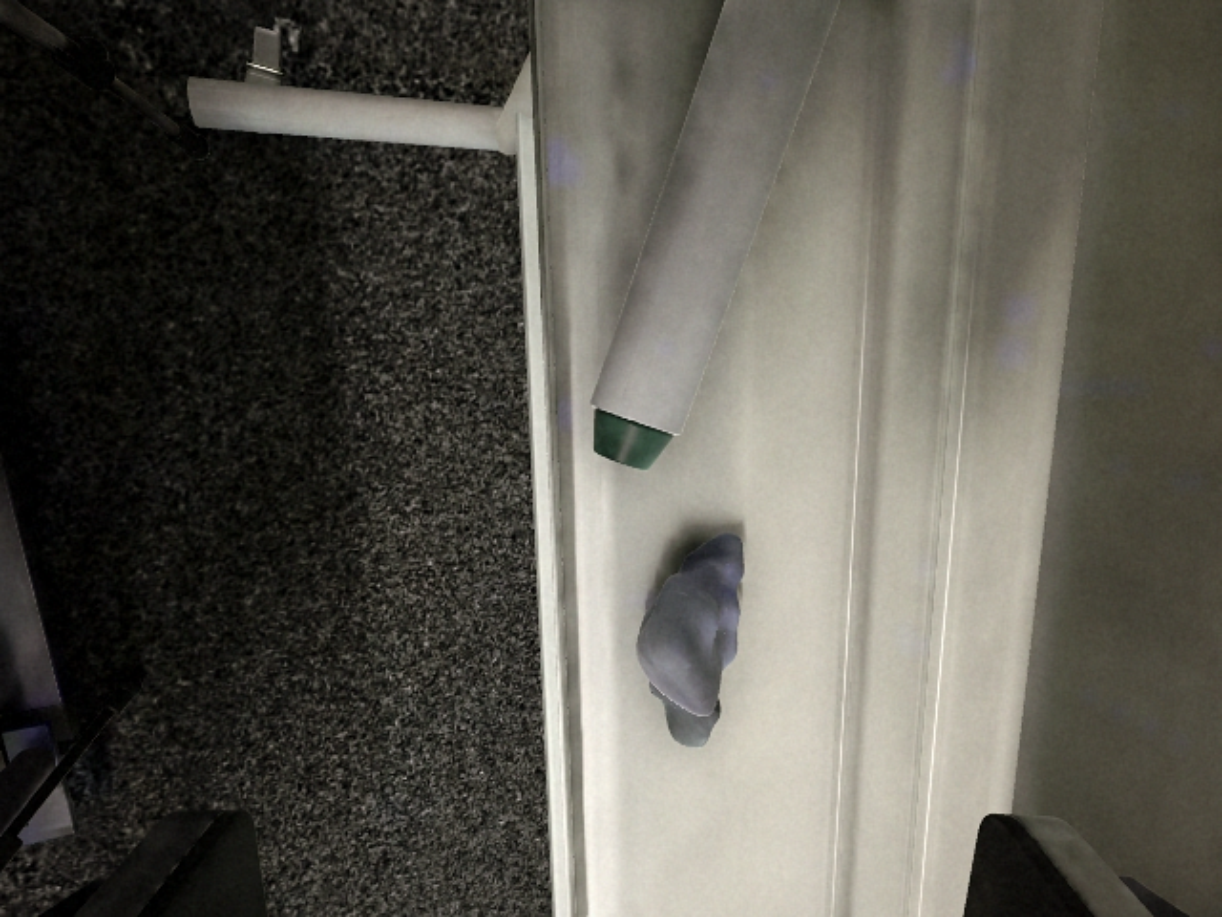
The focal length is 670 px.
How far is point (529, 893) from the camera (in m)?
0.926
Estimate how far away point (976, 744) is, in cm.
14.1
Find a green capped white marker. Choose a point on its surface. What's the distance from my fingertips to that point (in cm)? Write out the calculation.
Where the fingertips would meet: at (614, 836), depth ≈ 7.2 cm
Green capped white marker: at (663, 365), depth ≈ 11.4 cm
Forward = object depth − fingertip depth = 11.4 − 7.2 = 4.2 cm
Right of the fingertips ≈ 0.9 cm
Down from the fingertips ≈ -5.6 cm
Distance = √(forward² + right² + down²) = √(4.2² + 0.9² + (-5.6)²) = 7.1 cm
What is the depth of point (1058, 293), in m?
0.125
